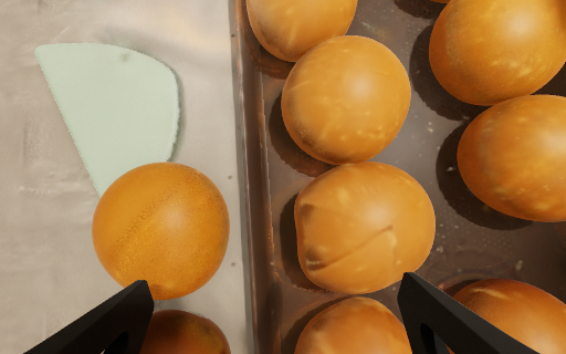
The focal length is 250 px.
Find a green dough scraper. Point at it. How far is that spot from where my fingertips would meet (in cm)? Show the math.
Where the fingertips would meet: pixel (275, 288), depth: about 9.0 cm
Green dough scraper: pixel (124, 131), depth: about 22.6 cm
Forward = object depth - fingertip depth = 22.6 - 9.0 = 13.6 cm
Right of the fingertips: about -13.9 cm
Down from the fingertips: about -8.1 cm
Distance = sqrt(forward^2 + right^2 + down^2) = sqrt(13.6^2 + (-13.9)^2 + (-8.1)^2) = 21.1 cm
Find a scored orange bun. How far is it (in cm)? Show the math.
Position in the image: (343, 225)
Edges: (296, 233), (435, 220)
Size in the image = sqrt((435 - 296)^2 + (233 - 220)^2) = 140 px
True size: about 9.2 cm
Depth = focal length * true size / size in the image = 250 * 9.2 / 140 = 16.4 cm
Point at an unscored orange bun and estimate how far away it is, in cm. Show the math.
Position in the image: (154, 228)
Edges: (160, 161), (160, 299)
Size in the image = 299 - 161 = 138 px
True size: about 9.4 cm
Depth = focal length * true size / size in the image = 250 * 9.4 / 138 = 17.0 cm
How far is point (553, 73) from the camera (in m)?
0.188
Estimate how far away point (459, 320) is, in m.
0.060
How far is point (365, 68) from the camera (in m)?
0.164
